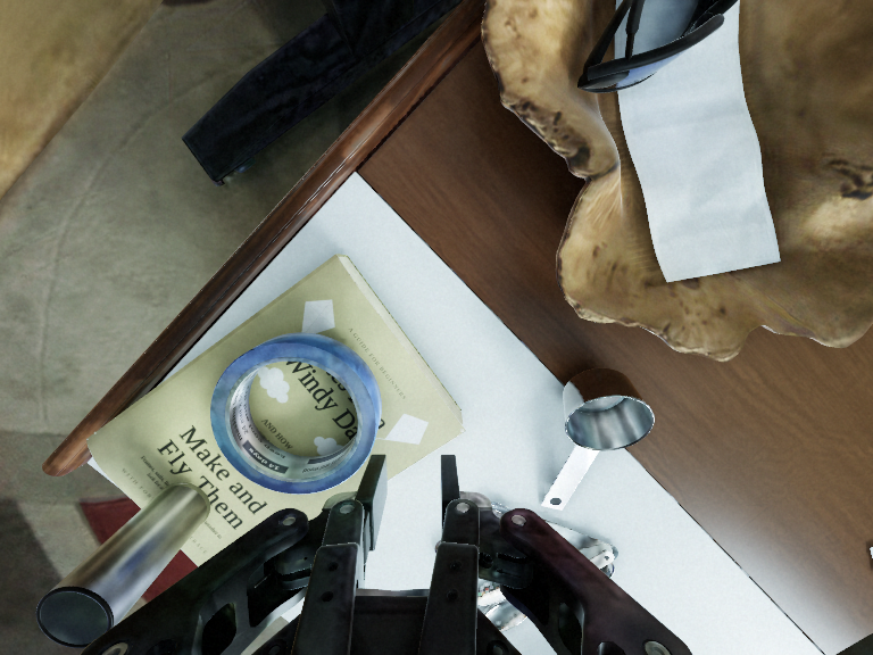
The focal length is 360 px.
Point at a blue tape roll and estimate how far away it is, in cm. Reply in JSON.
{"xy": [257, 467], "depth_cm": 21.1}
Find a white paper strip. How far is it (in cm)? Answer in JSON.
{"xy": [700, 199], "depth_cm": 21.9}
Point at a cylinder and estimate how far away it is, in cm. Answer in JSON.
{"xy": [113, 578], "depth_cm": 17.2}
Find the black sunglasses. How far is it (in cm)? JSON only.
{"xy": [701, 17], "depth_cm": 19.2}
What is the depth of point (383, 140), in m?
0.242
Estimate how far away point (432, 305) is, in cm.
25.5
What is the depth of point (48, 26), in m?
0.587
